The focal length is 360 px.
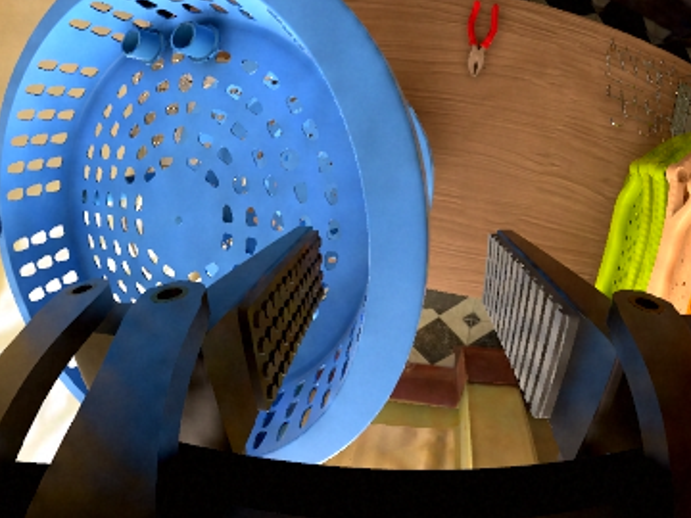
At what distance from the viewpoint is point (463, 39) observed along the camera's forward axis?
0.543 metres

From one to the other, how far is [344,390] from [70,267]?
0.241 meters

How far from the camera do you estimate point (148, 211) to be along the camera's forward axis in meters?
0.207

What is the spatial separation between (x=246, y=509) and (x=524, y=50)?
2.346 feet

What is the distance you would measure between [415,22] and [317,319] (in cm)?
60.2

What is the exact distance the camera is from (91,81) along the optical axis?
0.595ft

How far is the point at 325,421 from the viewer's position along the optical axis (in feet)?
0.466

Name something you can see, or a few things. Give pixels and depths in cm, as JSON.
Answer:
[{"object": "green crate", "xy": [663, 179], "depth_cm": 37.5}, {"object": "blue basket tier", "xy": [381, 185], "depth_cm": 10.8}]

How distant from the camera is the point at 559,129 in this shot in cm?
54.6

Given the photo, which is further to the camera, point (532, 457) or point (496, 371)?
point (496, 371)

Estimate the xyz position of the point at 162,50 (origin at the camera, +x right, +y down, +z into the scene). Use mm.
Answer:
(-109, -122, 169)

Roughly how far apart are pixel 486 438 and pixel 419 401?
14.65 inches

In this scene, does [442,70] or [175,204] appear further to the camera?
[442,70]

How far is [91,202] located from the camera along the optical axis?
0.219m

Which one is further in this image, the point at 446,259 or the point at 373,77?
the point at 446,259

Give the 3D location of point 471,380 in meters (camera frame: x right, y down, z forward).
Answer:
(0.471, 0.458, 1.247)

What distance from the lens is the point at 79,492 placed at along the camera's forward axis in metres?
0.016

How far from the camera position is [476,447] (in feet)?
3.014
